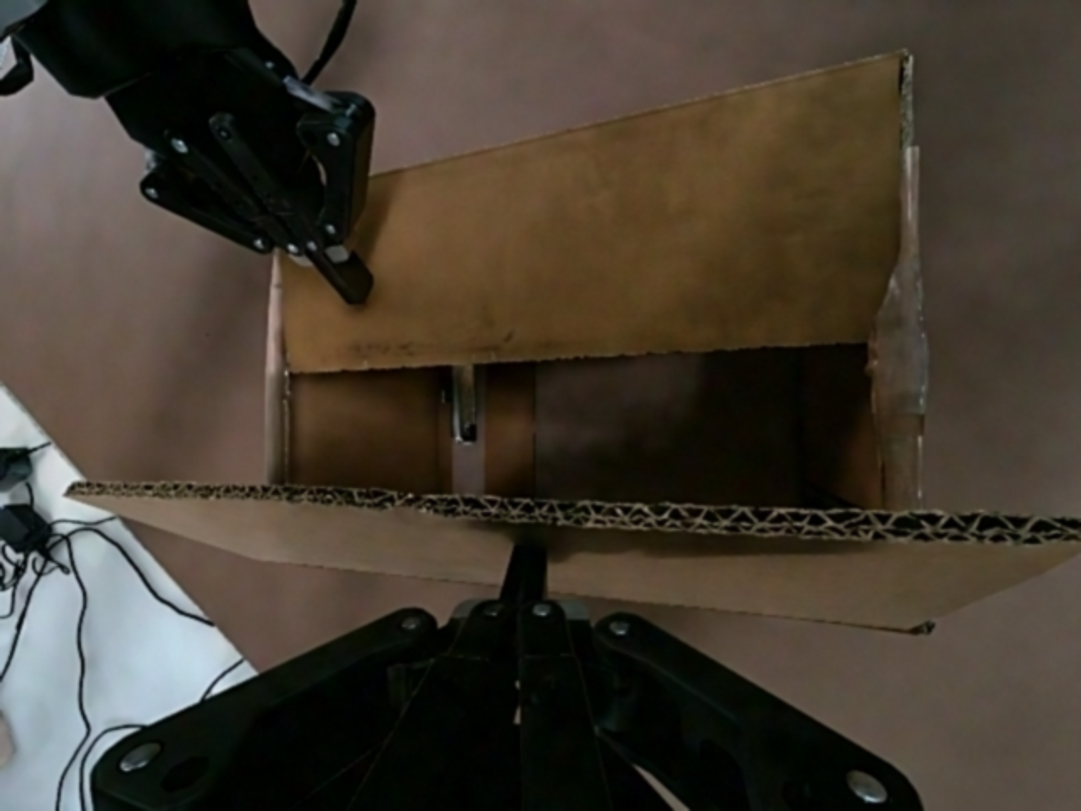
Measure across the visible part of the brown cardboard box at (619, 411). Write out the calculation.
True size ≈ 34.7 cm
Opposite edges: (143, 523), (927, 339)
Size in the image = sqrt((927 - 143)^2 + (523 - 339)^2) = 805 px
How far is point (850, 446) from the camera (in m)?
0.242
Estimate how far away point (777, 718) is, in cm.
7.9
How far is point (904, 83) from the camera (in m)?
0.189
